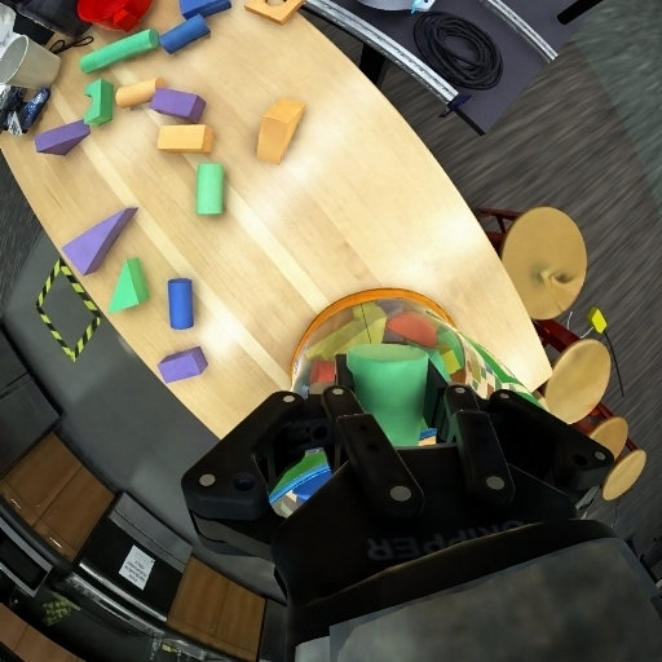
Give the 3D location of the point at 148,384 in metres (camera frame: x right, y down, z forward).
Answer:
(-1.085, 0.318, 1.710)

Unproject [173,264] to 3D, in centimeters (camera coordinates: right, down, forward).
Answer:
(-25.2, -10.7, 47.6)

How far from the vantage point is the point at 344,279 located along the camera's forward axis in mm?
485

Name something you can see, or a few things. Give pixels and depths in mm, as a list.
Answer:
- orange block (286,9): 322 mm
- long green cylinder (128,47): 314 mm
- purple triangle (98,243): 423 mm
- green triangle (128,279): 446 mm
- orange cylinder (144,88): 342 mm

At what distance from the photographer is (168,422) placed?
5.871ft

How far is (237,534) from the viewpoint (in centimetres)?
6.9

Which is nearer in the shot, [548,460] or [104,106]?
[548,460]

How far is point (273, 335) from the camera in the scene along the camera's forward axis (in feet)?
1.691

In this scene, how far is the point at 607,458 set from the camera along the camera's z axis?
7.4 centimetres

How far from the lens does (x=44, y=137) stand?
33.2cm

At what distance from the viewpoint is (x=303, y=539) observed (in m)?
0.061

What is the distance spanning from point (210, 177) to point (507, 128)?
5.165 ft

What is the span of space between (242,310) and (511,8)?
842 mm

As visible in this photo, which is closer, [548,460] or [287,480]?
[548,460]

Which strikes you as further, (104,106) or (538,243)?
(538,243)

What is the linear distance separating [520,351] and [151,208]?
0.677m

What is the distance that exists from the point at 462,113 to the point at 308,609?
672 millimetres

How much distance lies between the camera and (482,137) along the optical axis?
1.276 metres
